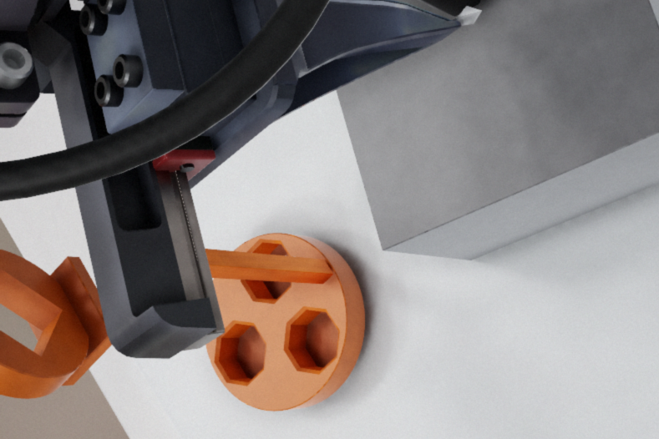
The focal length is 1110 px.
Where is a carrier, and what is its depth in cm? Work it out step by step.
Position in the image: (299, 335)
Opposite edges: (284, 233), (285, 410)
Size in pixels = √((285 − 284)² + (410 − 233)²) = 177 px
Real size ≈ 5.3 cm
Depth = focal length × real size ÷ size in pixels = 1110 × 5.3 ÷ 177 = 33.2 cm
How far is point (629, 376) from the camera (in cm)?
29.7
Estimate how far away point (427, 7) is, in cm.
27.9
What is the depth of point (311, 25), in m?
0.126
